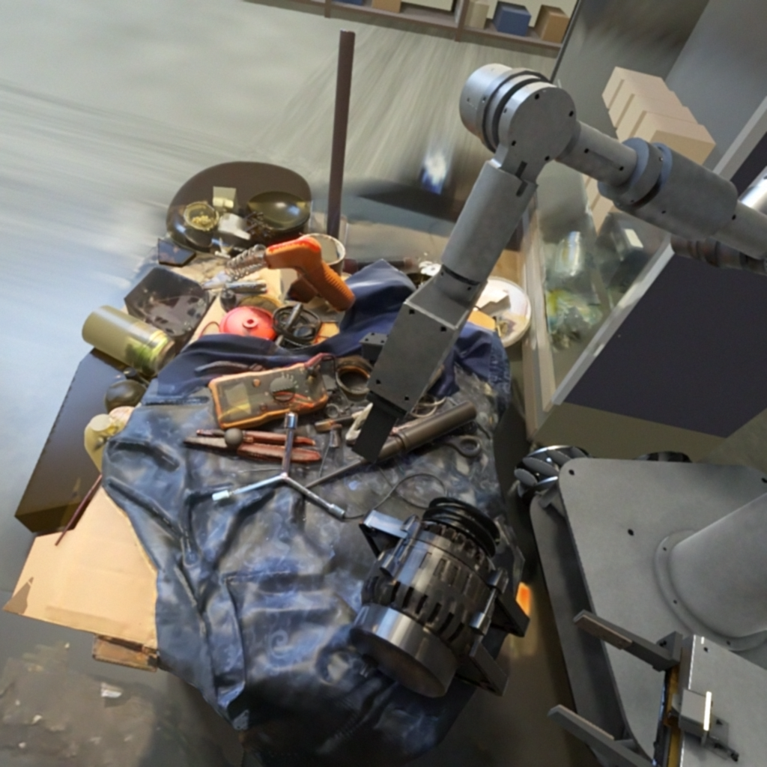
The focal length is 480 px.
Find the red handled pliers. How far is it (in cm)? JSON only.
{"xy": [258, 451], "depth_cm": 64.8}
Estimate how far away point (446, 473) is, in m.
0.689
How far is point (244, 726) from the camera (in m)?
0.482
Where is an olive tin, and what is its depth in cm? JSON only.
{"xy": [122, 330], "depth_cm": 109.7}
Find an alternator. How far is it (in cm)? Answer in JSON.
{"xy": [426, 580], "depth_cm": 46.3}
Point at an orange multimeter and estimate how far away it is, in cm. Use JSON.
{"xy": [261, 405], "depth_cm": 66.9}
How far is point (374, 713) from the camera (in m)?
0.500
